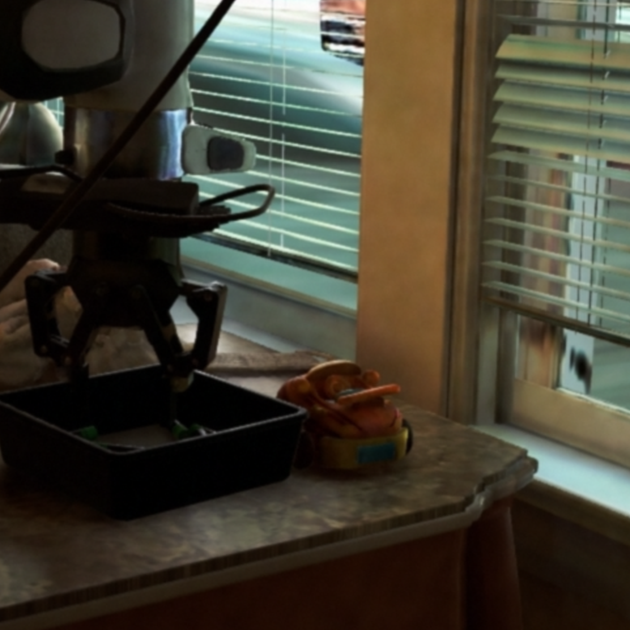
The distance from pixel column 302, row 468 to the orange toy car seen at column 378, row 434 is 0.06m.
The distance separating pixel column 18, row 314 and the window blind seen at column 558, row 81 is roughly 0.50m.
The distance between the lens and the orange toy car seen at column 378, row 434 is 1.14m.
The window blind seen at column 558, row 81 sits 1.28m from the camera.
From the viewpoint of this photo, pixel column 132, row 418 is 1.21m away.
